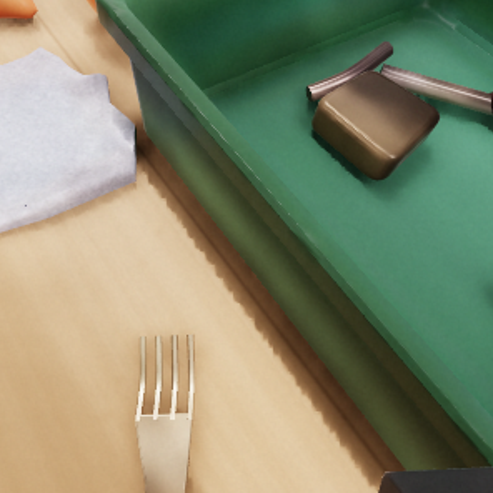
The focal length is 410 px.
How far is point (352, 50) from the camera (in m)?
0.28
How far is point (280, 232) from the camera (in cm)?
14.7
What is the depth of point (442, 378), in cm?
11.8
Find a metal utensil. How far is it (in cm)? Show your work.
Location: (174, 447)
Edges: (138, 449), (189, 453)
Size in pixels = sqrt((189 - 138)^2 + (453 - 449)^2) = 51 px
Real size ≈ 2.0 cm
Depth = focal length * real size / size in pixels = 410 * 2.0 / 51 = 16.1 cm
